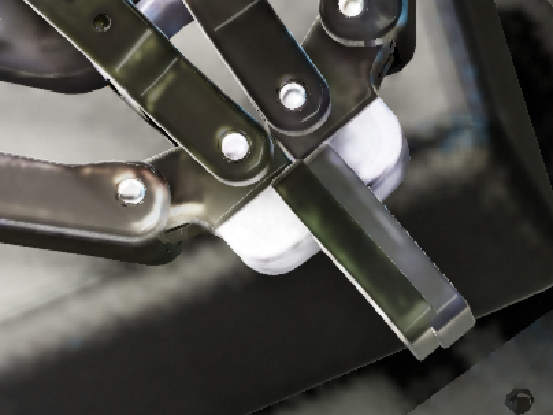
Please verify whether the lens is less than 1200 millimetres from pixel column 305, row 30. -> Yes.
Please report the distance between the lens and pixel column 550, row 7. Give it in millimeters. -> 695 millimetres.
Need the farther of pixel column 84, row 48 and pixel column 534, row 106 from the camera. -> Pixel column 534, row 106.
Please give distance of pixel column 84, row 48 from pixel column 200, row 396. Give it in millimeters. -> 91 millimetres.
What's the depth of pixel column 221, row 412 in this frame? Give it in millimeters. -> 645 millimetres.
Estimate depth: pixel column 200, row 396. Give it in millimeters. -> 641 millimetres.
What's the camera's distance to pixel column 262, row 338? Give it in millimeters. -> 632 millimetres.
